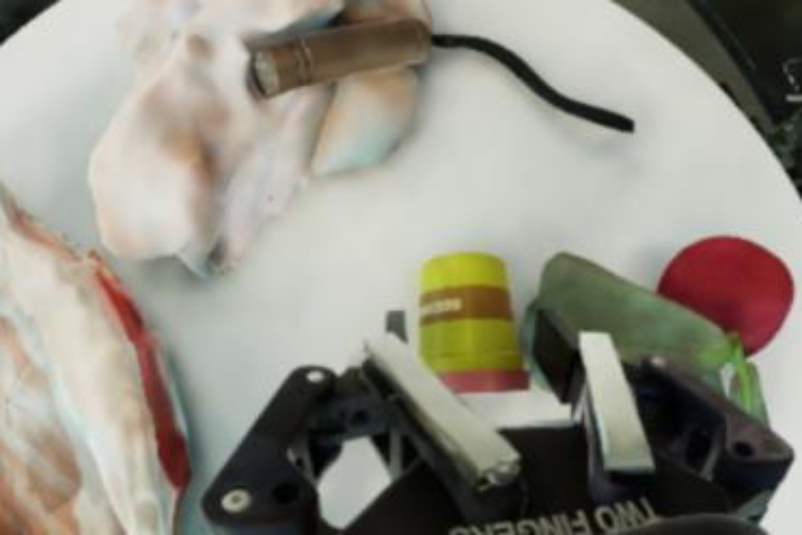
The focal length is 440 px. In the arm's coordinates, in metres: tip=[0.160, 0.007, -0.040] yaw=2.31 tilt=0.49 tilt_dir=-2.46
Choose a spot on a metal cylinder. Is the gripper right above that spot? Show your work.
Metal cylinder: pixel (294, 65)
Where the gripper would land: (456, 331)
Error right in the image ≈ -0.069 m
Error up in the image ≈ 0.109 m
Image right, in the arm's axes = (cos(yaw), sin(yaw)) = (cos(2.31), sin(2.31)) = (-0.674, 0.739)
Image up, in the arm's axes = (-sin(yaw), cos(yaw)) = (-0.739, -0.674)
Move = error right · image right + error up · image up = -0.069 · (-0.674, 0.739) + 0.109 · (-0.739, -0.674) = (-0.034, -0.124) m
Goal = tip + move = (0.160, 0.007) + (-0.034, -0.124) = (0.126, -0.117) m
Distance to move = √((-0.034)² + (-0.124)²) = 0.129 m
Lined up (within 0.02 m)? 0.129 ≥ 0.02, so no
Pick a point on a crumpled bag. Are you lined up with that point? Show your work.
Crumpled bag: pixel (210, 3)
Where the gripper would land: (456, 331)
Error right in the image ≈ -0.102 m
Error up in the image ≈ 0.133 m
Image right, in the arm's axes = (cos(yaw), sin(yaw)) = (cos(2.31), sin(2.31)) = (-0.674, 0.739)
Image up, in the arm's axes = (-sin(yaw), cos(yaw)) = (-0.739, -0.674)
Move = error right · image right + error up · image up = -0.102 · (-0.674, 0.739) + 0.133 · (-0.739, -0.674) = (-0.030, -0.165) m
Goal = tip + move = (0.160, 0.007) + (-0.030, -0.165) = (0.130, -0.158) m
Distance to move = √((-0.030)² + (-0.165)²) = 0.168 m
Lined up (within 0.02 m)? 0.168 ≥ 0.02, so no
